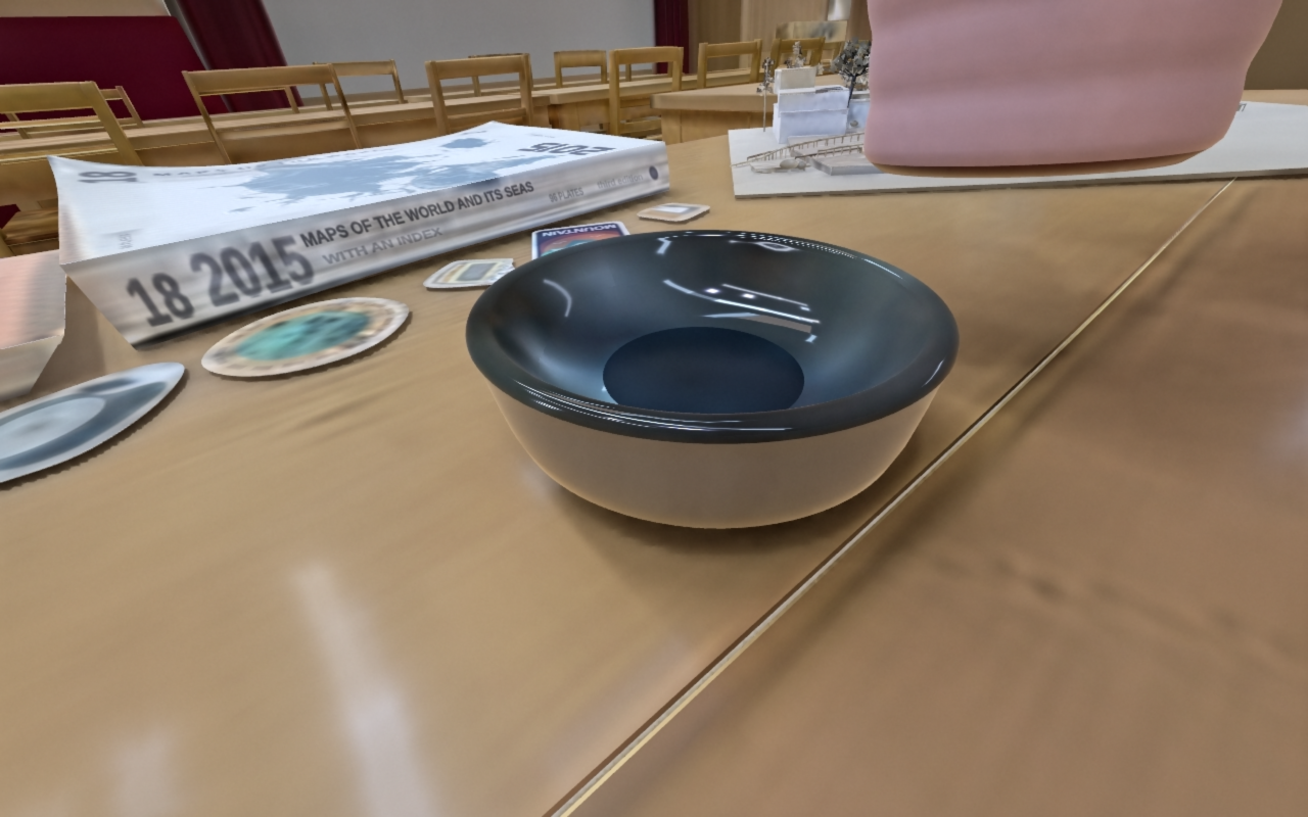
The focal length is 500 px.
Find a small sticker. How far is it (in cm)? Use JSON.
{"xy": [482, 274], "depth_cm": 21.8}
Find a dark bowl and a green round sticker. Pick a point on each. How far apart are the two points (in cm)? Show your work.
Dark bowl: pixel (594, 367), depth ≈ 11.3 cm
Green round sticker: pixel (268, 353), depth ≈ 16.5 cm
Gap across the image ≈ 11.3 cm
Depth gap = 16.5 - 11.3 = 5.2 cm
Total distance = √(gap across the image² + depth gap²) = √(11.3² + 5.2²) = 12.4 cm
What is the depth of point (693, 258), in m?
0.135
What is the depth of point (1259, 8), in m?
0.077
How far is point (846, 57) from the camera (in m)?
0.471
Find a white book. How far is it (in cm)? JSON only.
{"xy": [151, 231], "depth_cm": 18.9}
